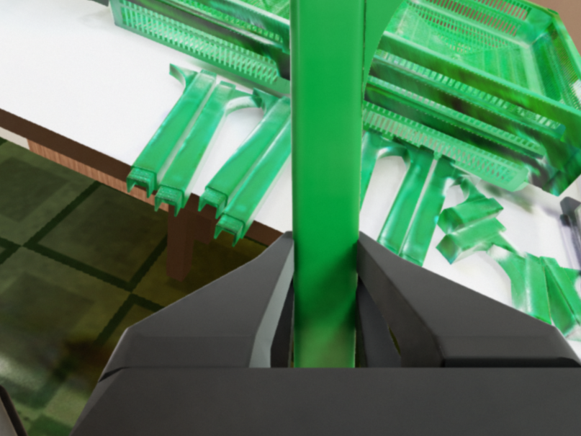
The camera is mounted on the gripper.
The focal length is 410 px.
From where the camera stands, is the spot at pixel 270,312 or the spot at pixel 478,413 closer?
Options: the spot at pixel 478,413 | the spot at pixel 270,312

the spot at pixel 478,413

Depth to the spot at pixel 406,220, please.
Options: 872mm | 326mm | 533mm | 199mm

326mm

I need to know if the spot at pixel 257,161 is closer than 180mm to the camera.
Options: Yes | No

No

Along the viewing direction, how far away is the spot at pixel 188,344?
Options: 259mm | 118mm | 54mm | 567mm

54mm

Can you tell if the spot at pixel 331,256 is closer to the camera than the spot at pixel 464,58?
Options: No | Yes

Yes

